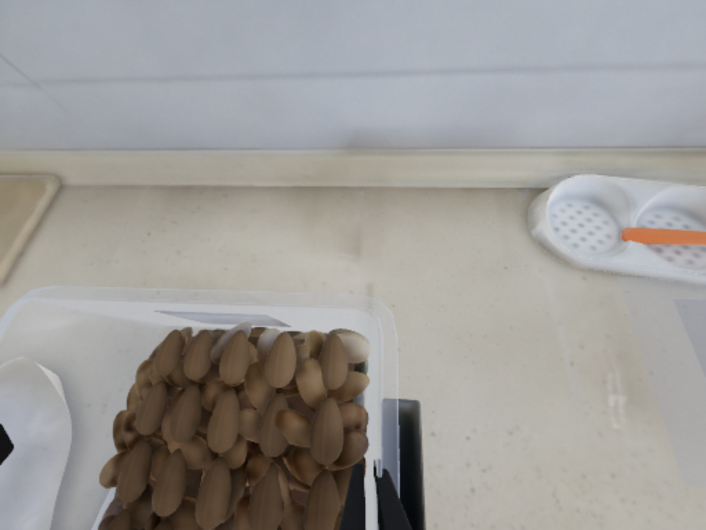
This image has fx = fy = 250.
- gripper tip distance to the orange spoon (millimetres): 381
